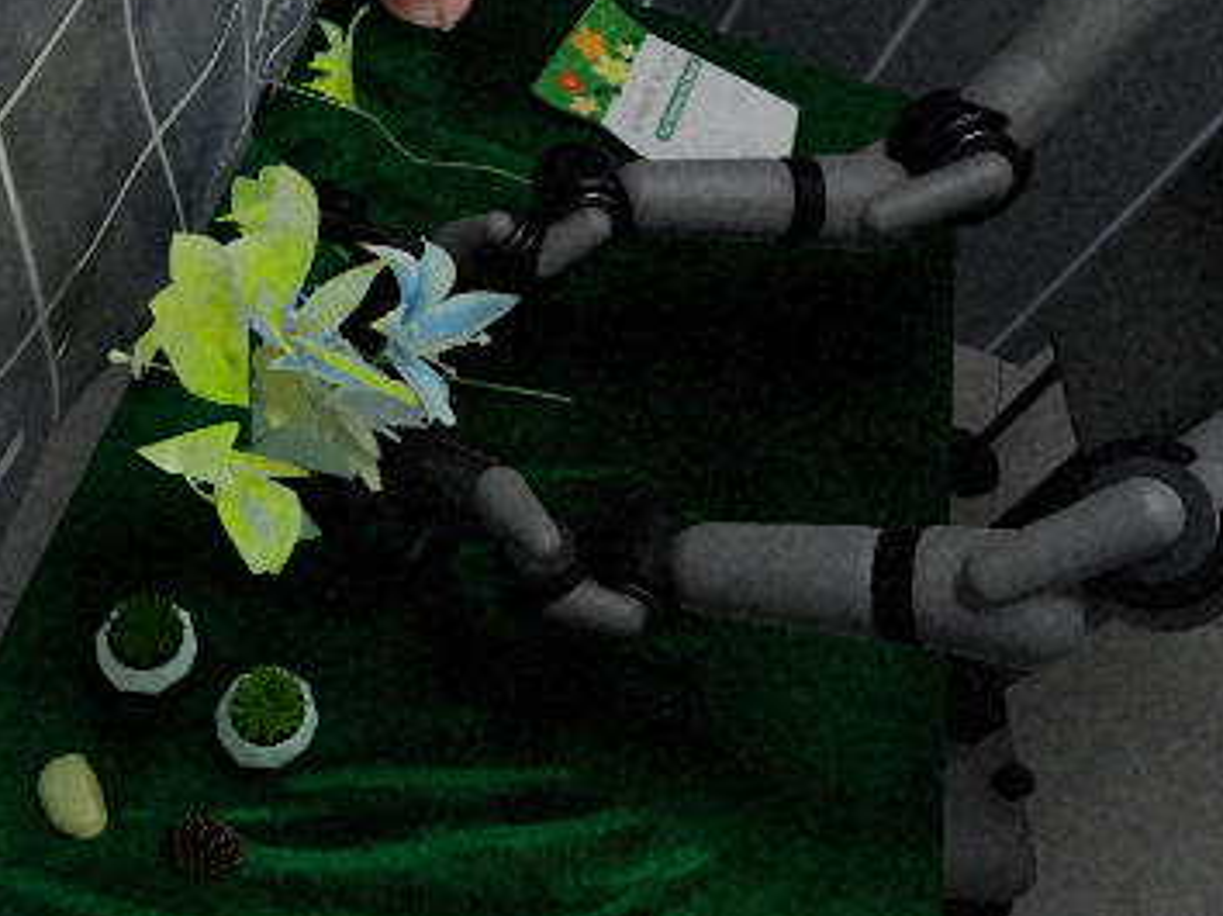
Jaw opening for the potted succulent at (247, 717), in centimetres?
roughly 6.2 centimeters
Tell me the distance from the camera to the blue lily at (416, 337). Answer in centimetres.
roughly 78.9 centimeters
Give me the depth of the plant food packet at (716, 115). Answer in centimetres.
roughly 128.6 centimeters
